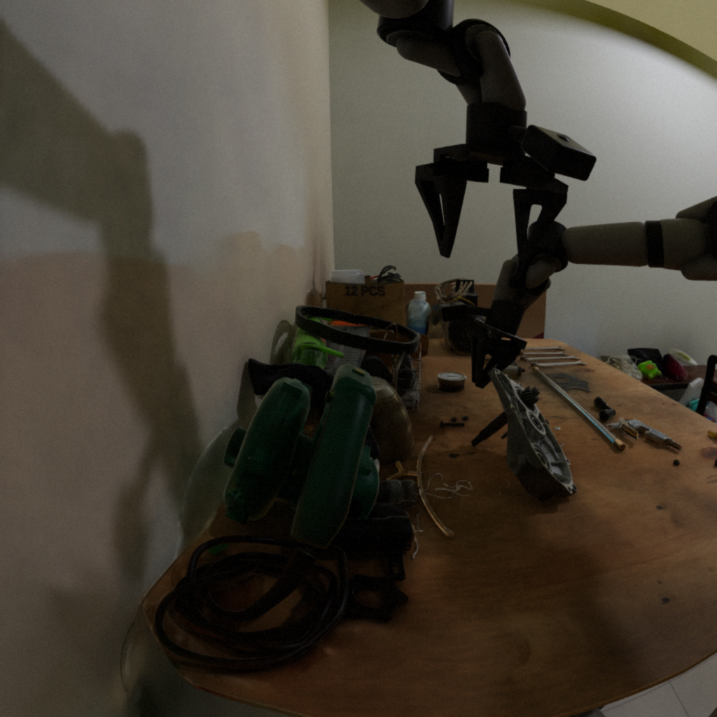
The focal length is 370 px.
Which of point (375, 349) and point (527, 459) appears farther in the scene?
point (375, 349)

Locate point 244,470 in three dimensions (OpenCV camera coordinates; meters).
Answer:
(-0.095, 0.093, 0.286)

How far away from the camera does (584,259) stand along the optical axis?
16.62 inches

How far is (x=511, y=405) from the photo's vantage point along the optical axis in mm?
417

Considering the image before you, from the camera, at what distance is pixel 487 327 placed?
54.2cm

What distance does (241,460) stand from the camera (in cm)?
29.0

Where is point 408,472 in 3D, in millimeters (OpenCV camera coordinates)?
(65, 147, 456)

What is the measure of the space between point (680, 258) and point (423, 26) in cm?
39.4

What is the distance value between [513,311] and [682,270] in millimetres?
269

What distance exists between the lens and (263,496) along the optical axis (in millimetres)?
292

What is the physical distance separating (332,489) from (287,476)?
0.357 ft

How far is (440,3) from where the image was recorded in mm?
189

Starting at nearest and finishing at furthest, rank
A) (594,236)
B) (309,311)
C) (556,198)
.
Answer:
1. (556,198)
2. (594,236)
3. (309,311)

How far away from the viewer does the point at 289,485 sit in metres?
0.323

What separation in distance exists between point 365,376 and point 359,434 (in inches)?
2.81

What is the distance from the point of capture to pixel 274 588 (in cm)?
19.3

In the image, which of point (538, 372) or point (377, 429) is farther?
point (538, 372)
